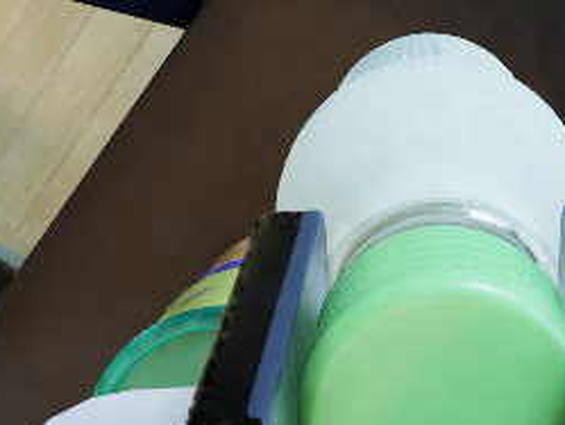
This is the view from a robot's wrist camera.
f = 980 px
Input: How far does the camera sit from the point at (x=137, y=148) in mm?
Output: 427
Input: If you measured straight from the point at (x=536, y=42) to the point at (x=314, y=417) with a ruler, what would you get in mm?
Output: 339
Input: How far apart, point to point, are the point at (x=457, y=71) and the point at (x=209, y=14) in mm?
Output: 284
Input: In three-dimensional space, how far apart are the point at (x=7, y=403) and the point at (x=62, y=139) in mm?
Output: 777
